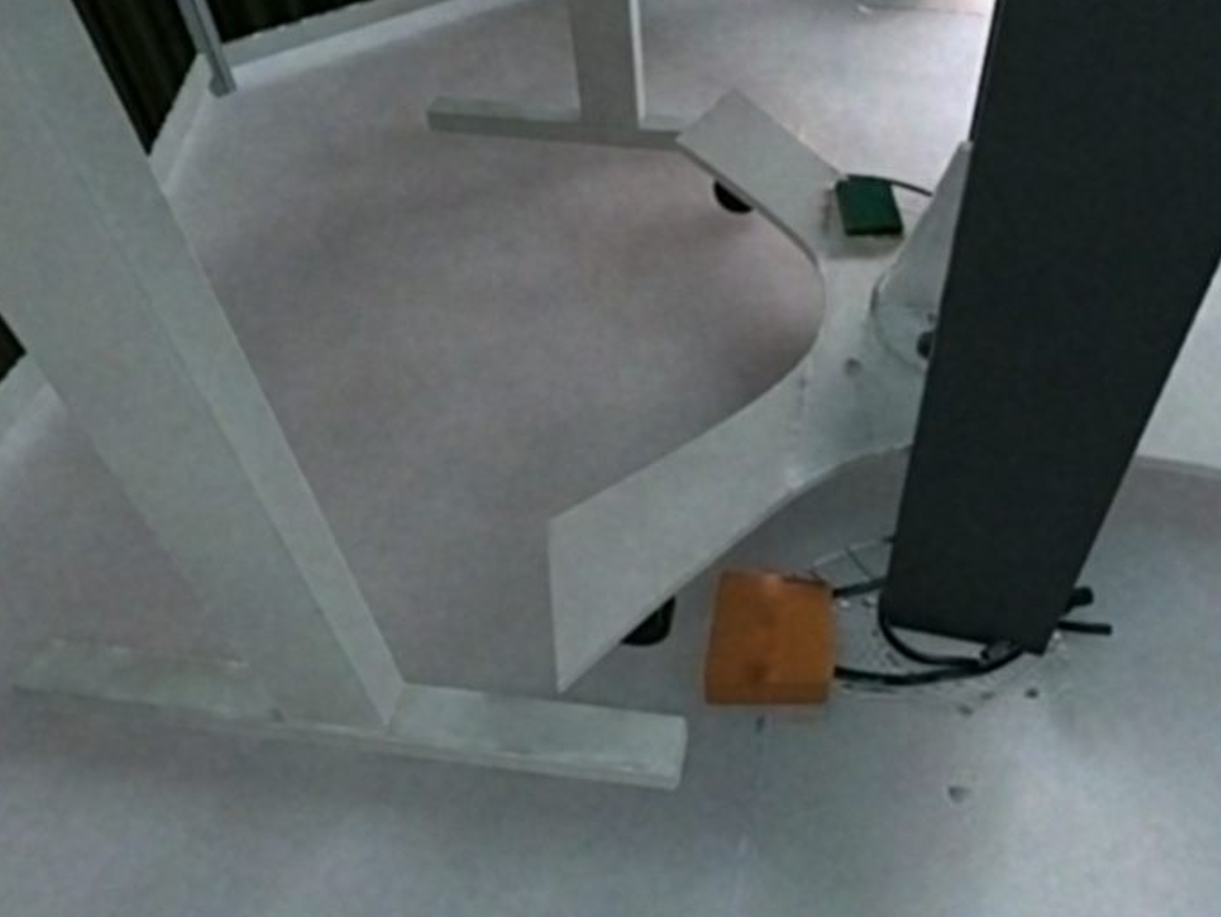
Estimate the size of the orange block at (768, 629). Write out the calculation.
Physical size ≈ 11.1 cm
Endpoints: (768, 574), (768, 705)
Apparent size = 705 − 574 = 131 px
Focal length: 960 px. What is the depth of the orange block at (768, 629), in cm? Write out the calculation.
Depth = focal length × physical size ÷ apparent size = 960 × 11.1 ÷ 131 = 81.3 cm
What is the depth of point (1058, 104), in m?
0.473
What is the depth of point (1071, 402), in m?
0.605
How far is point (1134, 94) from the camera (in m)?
0.461
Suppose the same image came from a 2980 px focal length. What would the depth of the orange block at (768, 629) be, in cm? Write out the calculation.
Depth = focal length × physical size ÷ apparent size = 2980 × 11.1 ÷ 131 = 252.5 cm
